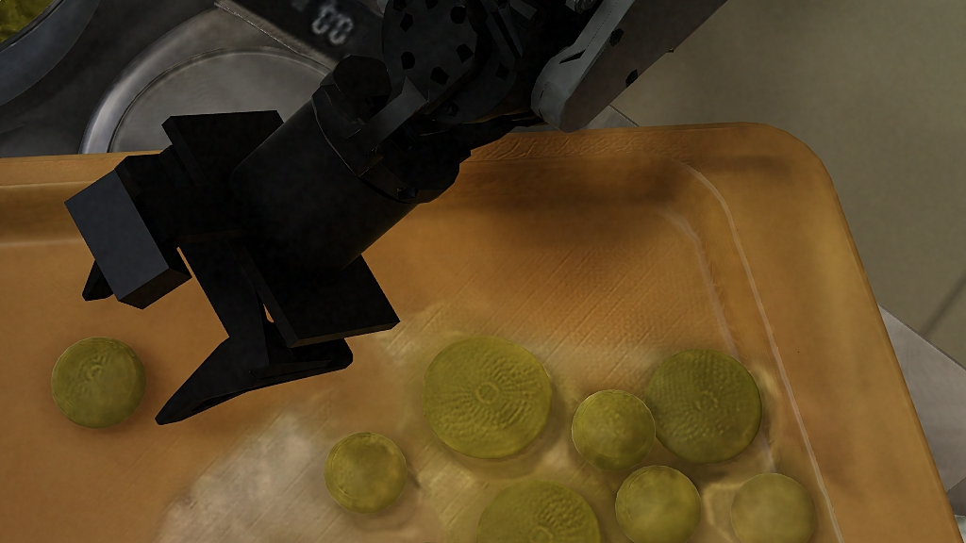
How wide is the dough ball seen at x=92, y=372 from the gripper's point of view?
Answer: 3.9 cm.
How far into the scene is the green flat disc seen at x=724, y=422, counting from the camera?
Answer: 102.7 cm.
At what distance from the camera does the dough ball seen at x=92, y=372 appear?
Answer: 99.8 cm.
